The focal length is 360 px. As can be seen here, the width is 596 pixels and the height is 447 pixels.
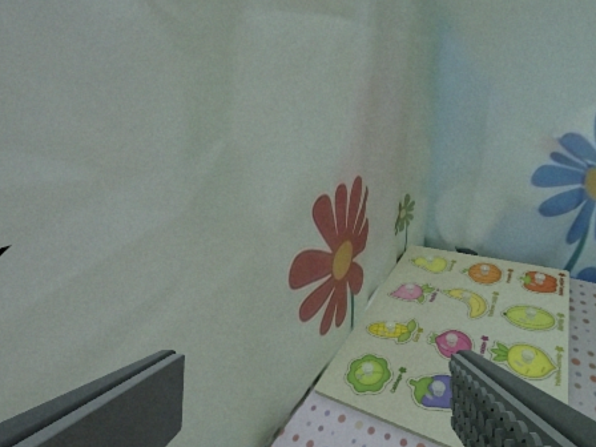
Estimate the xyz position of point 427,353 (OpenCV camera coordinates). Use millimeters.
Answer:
(145, 144, 380)

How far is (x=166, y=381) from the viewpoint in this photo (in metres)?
0.094

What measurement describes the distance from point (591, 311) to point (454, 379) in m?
0.434

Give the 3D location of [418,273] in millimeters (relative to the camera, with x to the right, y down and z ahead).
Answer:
(178, 75, 504)

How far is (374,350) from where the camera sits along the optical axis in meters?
0.398

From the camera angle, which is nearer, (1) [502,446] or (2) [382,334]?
(1) [502,446]

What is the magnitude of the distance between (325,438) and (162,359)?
29.0 cm

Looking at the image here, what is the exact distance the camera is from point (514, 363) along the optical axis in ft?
1.132

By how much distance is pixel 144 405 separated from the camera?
0.273 feet

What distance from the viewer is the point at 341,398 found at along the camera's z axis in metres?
0.354

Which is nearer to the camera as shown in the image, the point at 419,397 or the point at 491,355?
the point at 419,397

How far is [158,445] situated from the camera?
0.090 metres

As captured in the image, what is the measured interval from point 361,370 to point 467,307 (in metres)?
0.160

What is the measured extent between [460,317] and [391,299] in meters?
0.089

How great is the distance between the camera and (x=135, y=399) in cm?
8.0

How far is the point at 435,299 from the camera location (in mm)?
449

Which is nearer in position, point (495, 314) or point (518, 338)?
point (518, 338)

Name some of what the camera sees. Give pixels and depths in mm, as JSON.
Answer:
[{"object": "puzzle board", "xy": [419, 362], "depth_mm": 371}]
